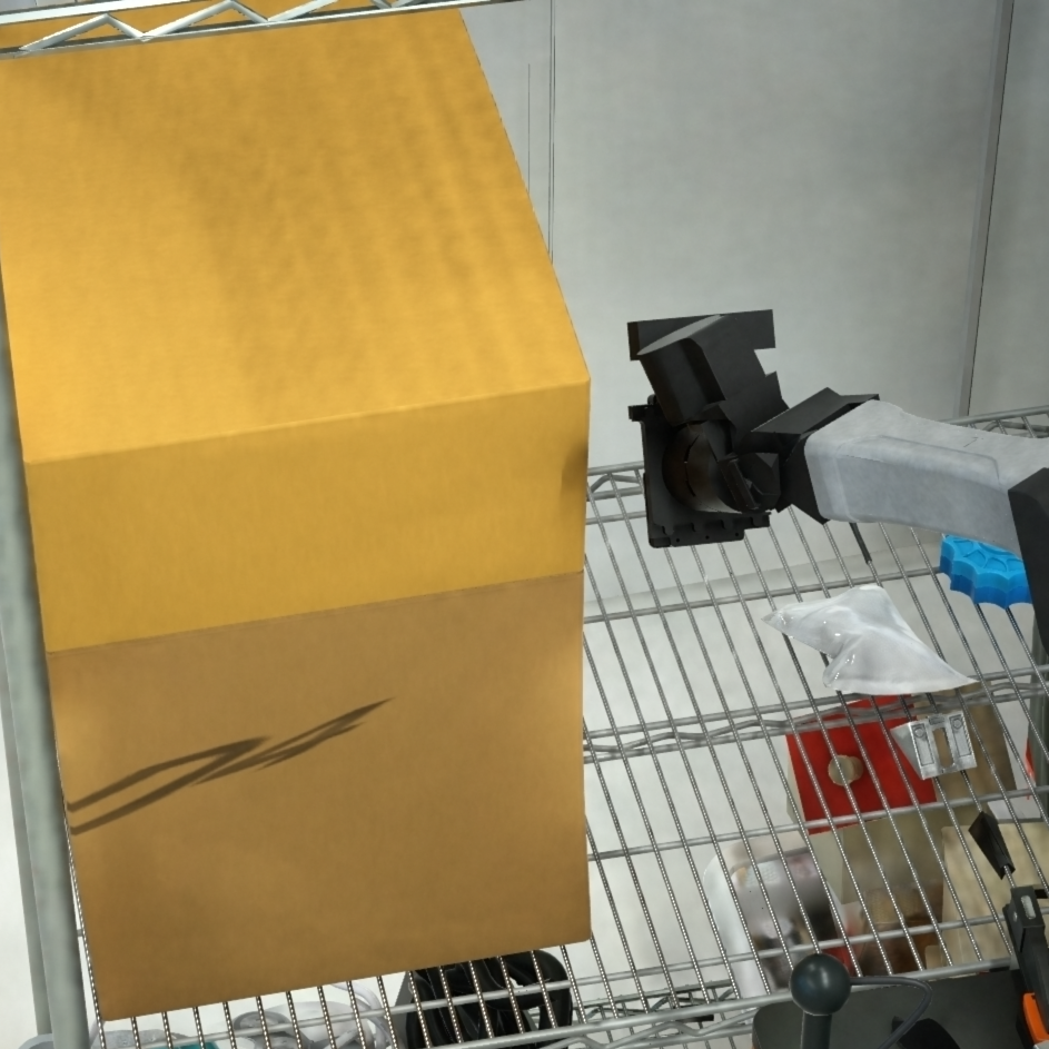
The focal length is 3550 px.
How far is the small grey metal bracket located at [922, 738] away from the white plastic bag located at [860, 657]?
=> 0.07 m
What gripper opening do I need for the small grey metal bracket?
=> 0.04 m
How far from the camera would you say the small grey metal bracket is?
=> 2.40 m
